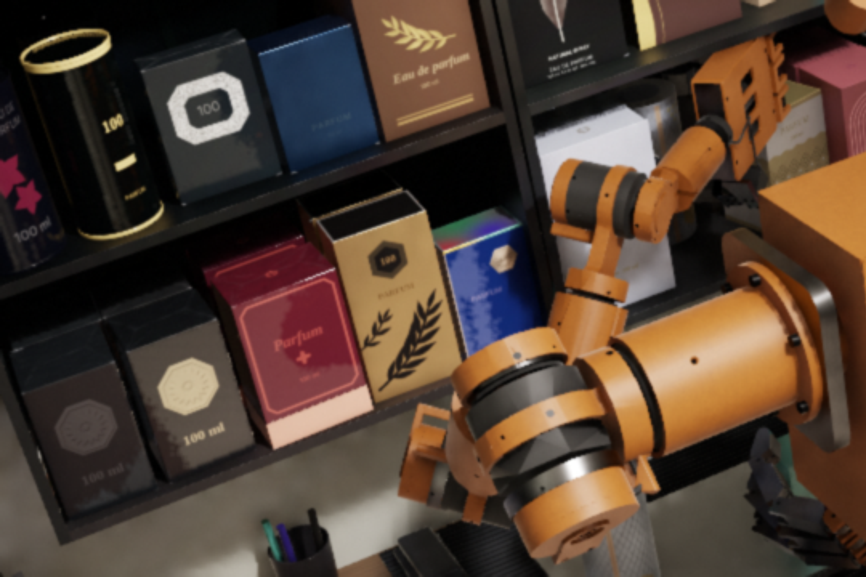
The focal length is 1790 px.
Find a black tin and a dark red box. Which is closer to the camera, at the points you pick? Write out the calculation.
Black tin: at (85, 116), depth: about 163.8 cm
Dark red box: at (342, 404), depth: about 184.8 cm
Comparison: 163.8 < 184.8
Closer to the camera: black tin
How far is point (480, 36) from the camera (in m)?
1.77
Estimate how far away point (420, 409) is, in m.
1.71
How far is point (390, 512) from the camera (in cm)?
223.1
